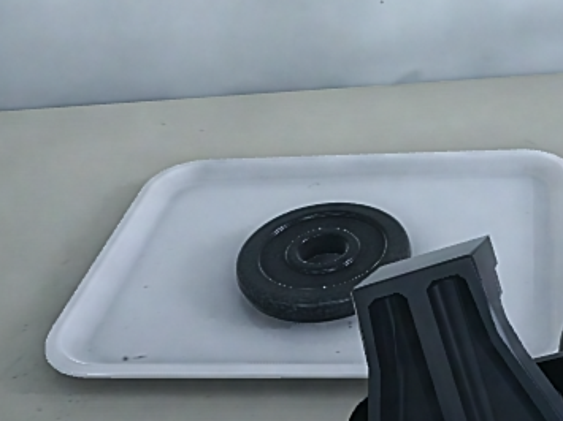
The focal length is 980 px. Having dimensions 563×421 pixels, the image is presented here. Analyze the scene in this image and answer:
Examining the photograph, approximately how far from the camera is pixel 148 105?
2.474ft

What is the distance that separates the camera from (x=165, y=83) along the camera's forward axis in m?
0.75

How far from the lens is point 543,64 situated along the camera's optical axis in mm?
690

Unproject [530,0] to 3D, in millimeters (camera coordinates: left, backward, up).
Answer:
(-176, -667, 148)

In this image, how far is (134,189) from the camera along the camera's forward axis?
0.65 m

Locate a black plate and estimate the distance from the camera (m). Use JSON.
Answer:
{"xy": [298, 233], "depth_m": 0.542}

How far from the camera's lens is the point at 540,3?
0.67m

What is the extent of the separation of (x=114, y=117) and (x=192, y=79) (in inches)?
2.49

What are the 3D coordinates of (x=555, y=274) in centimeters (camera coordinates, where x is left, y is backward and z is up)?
(-13.9, -48.9, -3.3)

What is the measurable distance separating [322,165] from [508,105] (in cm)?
14.7

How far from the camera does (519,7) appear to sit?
671mm

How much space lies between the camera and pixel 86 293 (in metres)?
0.54

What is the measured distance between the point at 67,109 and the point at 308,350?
1.216ft

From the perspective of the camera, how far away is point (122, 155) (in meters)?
0.69

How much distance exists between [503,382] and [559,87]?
55.9 centimetres
